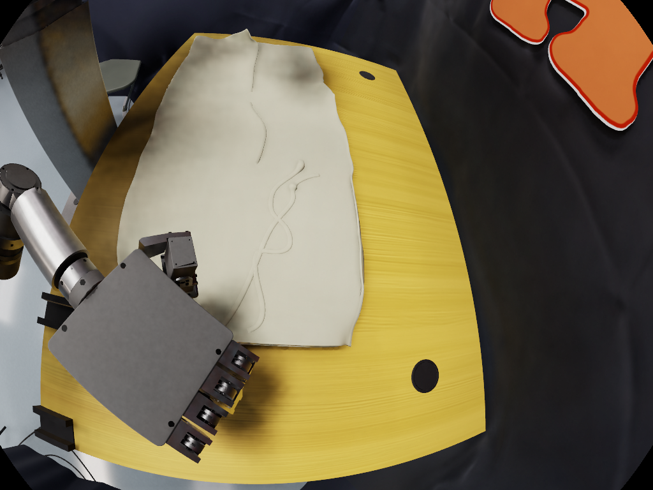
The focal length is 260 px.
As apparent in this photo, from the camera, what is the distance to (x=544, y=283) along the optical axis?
283 millimetres

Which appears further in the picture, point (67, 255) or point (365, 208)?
point (365, 208)

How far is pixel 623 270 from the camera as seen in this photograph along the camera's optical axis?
0.149 m

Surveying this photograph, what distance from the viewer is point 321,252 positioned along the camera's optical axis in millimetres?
425

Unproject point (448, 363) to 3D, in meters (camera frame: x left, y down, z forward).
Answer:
(-0.221, 0.215, 0.409)

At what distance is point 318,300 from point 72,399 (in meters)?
0.428

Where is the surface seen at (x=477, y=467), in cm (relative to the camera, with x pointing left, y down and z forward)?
(-28.6, 42.0, 31.3)

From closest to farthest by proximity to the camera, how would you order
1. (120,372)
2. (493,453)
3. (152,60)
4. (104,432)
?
(120,372) → (104,432) → (493,453) → (152,60)

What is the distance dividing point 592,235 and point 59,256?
0.530 metres

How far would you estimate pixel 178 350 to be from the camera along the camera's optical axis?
179mm

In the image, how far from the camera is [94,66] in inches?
11.06

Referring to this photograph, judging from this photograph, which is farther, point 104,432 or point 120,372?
point 104,432

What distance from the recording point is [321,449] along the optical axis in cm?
29.7

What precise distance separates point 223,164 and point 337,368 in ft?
1.301

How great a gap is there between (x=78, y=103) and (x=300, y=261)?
1.704 ft

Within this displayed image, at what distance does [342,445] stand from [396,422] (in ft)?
0.310

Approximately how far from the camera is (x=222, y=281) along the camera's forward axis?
0.359 meters

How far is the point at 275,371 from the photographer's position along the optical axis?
0.332 metres

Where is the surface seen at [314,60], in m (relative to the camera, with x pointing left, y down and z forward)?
(0.038, -0.589, 0.702)

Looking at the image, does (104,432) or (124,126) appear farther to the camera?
(124,126)

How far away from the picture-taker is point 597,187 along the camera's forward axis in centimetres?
18.0

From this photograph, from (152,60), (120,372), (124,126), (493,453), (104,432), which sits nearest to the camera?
(120,372)

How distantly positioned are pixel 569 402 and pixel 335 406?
1.119 ft
